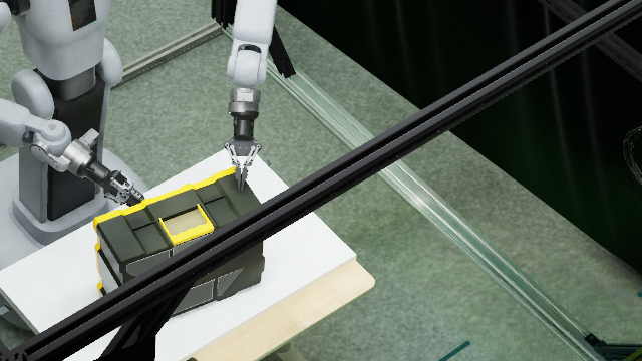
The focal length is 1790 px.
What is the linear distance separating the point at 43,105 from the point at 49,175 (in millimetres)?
372

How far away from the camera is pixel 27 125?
4430 mm

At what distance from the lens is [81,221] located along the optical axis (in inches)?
199.71

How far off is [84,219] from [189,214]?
0.80 meters

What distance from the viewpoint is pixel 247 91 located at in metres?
4.30

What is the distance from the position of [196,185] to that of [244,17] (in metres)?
0.43

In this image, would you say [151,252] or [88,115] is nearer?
[151,252]

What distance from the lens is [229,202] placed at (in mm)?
4371

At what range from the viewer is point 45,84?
4567 mm

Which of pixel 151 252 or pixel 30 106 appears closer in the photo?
pixel 151 252

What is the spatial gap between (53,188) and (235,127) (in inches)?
30.48

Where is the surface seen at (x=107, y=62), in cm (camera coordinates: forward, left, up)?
(464.3, 55.4, 30.6)

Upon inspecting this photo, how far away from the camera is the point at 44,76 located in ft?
15.13

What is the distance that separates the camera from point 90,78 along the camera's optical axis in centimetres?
461.8

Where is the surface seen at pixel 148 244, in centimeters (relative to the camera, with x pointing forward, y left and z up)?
(427.5, 41.2, -15.2)

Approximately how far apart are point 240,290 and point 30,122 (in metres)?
0.68

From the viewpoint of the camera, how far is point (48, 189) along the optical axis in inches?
194.46

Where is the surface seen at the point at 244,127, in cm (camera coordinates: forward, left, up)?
(436.5, 18.8, 12.9)

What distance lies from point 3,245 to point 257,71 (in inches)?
45.03

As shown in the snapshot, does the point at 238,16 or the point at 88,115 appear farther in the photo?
the point at 88,115

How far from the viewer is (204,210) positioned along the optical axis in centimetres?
434.7
